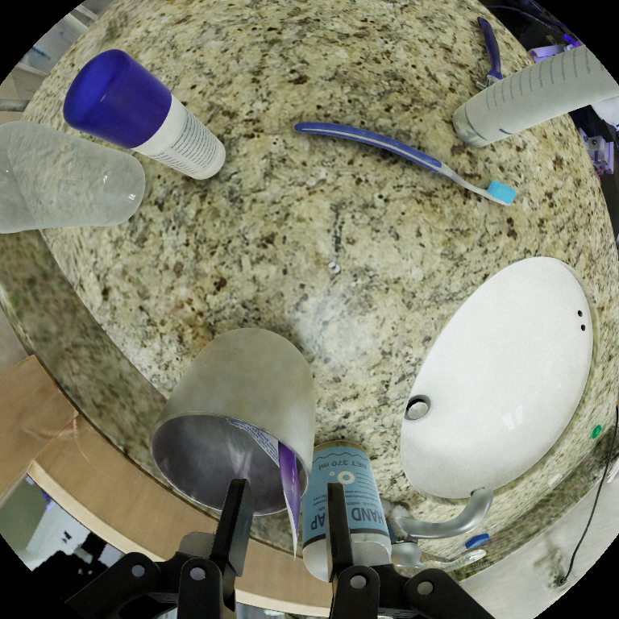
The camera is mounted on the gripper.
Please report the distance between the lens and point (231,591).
0.048 metres
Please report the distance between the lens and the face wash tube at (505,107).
0.093 metres
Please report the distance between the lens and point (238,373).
0.116 metres
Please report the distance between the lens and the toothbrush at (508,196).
0.155 metres
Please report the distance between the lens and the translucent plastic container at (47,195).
0.074 metres
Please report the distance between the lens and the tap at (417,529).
0.217 metres
